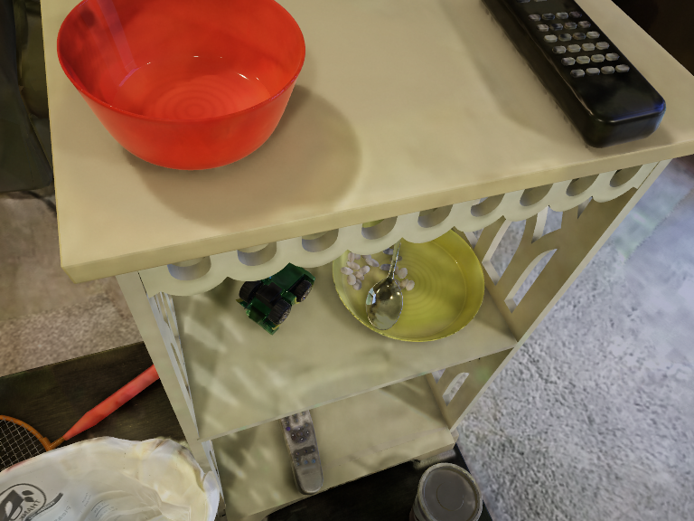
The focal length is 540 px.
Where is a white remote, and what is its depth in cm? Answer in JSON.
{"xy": [305, 443], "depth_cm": 82.3}
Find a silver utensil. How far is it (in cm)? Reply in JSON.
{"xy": [390, 306], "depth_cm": 63.2}
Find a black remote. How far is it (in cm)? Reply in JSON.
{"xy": [568, 49], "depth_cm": 33.2}
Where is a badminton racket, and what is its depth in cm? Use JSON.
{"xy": [131, 385], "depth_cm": 93.0}
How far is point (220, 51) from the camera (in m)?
0.322
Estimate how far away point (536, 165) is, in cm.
30.8
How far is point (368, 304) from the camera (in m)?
0.625
